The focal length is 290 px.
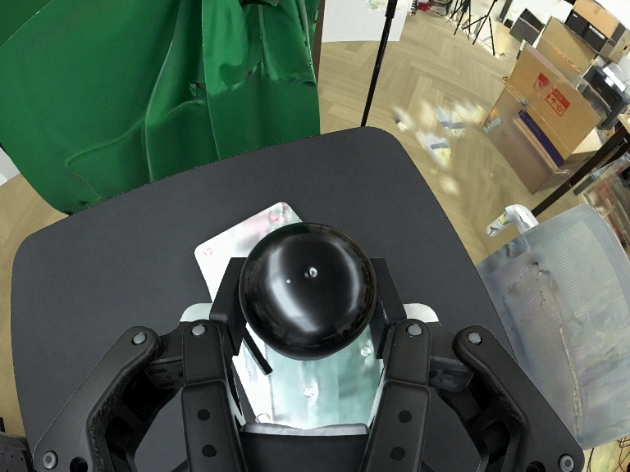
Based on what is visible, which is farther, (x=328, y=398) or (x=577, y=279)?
(x=577, y=279)

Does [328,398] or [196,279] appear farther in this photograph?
[196,279]

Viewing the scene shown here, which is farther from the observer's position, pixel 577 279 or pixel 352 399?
pixel 577 279

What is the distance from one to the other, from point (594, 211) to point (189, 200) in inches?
26.42

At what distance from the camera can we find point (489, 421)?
0.196 ft

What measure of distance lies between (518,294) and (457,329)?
0.327 metres

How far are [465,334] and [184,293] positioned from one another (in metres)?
0.307

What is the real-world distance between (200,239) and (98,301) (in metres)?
0.164

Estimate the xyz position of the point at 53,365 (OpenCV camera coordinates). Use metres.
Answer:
(-0.347, 0.171, 0.243)

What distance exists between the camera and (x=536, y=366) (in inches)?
17.52

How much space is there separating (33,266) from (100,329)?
0.618 ft

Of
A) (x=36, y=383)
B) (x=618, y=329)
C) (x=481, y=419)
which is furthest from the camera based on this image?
(x=618, y=329)

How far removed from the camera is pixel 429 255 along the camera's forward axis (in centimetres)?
34.8

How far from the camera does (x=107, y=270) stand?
1.016ft

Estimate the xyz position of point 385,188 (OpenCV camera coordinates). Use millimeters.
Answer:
(98, -65, 388)

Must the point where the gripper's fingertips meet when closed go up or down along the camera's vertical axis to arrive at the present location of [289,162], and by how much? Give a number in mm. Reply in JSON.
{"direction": "up", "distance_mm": 120}

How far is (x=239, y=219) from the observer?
354 mm

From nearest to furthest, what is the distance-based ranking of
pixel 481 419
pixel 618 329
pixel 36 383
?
1. pixel 481 419
2. pixel 36 383
3. pixel 618 329

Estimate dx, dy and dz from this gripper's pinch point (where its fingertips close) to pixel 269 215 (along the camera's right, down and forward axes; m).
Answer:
(-0.051, -0.040, 0.208)

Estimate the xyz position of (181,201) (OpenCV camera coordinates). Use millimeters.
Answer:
(-180, -46, 360)

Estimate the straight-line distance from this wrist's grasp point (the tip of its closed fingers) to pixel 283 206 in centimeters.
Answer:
22.4

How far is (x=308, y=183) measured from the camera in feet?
1.258

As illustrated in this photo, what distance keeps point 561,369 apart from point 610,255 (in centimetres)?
24.1

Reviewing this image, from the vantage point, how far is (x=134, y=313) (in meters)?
0.290

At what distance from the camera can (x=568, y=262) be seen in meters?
0.398

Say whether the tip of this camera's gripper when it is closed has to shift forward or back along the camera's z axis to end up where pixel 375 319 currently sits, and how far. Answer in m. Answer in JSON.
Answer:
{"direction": "back", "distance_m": 0.027}

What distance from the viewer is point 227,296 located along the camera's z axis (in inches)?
3.74
